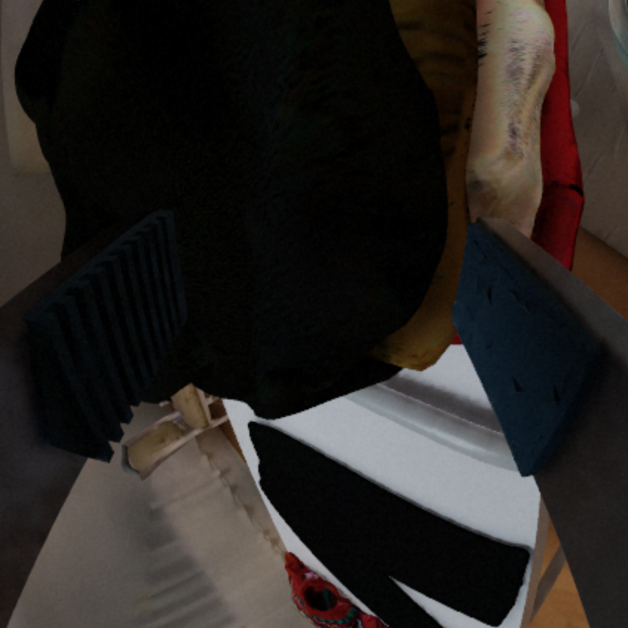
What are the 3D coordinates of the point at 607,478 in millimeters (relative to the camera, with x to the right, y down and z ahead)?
(29, 18, 29)

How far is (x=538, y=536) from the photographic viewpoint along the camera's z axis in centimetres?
27.0

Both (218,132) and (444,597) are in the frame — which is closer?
(218,132)

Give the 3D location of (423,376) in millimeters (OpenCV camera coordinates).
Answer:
(89, 53, 306)

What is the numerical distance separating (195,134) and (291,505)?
0.67m

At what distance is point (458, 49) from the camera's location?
0.08 metres

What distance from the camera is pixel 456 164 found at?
104mm

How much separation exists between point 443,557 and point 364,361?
0.36 meters

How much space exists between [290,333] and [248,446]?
0.67 meters

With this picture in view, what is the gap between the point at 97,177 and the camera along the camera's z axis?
17.2cm

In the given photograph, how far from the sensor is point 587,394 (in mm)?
34

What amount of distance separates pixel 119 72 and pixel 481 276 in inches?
5.82

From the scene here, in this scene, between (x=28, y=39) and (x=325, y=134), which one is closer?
(x=325, y=134)

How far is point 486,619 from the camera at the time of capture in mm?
345

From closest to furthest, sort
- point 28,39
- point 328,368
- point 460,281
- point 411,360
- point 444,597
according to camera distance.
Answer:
point 460,281
point 328,368
point 411,360
point 28,39
point 444,597

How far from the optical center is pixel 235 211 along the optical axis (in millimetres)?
137

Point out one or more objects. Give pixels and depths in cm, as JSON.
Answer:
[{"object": "black pants", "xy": [472, 570], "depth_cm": 33.1}, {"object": "black garment", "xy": [290, 244], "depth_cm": 9.4}]

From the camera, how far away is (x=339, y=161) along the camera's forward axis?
0.08m
